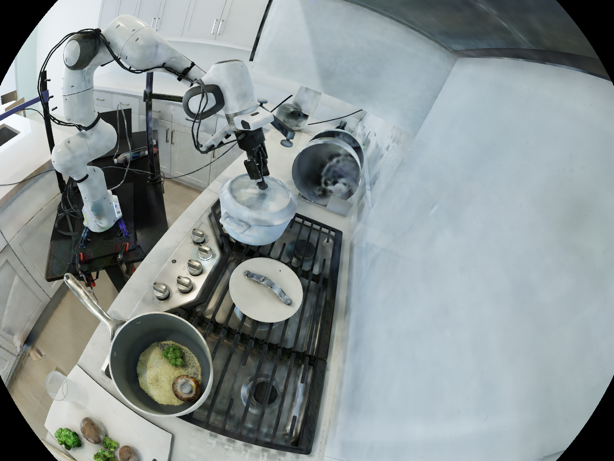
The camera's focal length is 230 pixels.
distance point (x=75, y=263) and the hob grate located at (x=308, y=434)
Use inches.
38.0 inches
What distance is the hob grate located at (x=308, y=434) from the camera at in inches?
14.6 inches
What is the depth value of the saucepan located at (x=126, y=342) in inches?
13.1 inches
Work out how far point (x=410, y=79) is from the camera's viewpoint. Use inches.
20.6 inches
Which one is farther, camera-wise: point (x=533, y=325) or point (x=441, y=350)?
point (x=441, y=350)
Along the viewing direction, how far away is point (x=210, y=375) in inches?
12.7 inches
